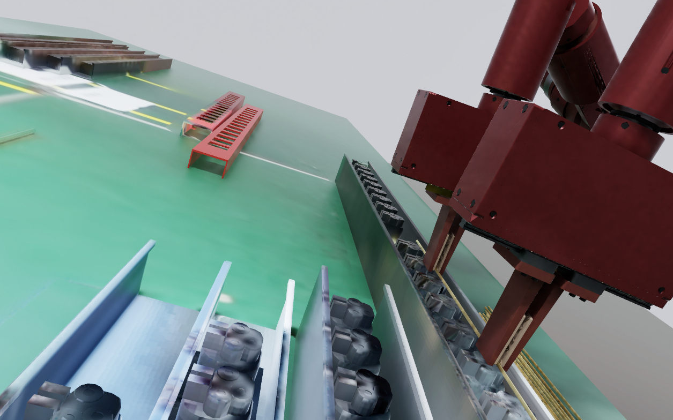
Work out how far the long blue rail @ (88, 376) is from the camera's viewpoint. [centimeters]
It's about 27.7 cm away.
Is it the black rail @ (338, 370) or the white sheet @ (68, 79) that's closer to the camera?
The closer one is the black rail.
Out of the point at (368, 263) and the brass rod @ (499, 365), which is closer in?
The brass rod @ (499, 365) is closer.
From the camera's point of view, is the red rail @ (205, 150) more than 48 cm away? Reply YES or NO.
YES
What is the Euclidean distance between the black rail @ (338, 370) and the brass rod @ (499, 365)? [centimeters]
Estimated: 11.9 cm.
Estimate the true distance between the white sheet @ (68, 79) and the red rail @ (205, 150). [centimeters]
My estimate is 53.8 cm.
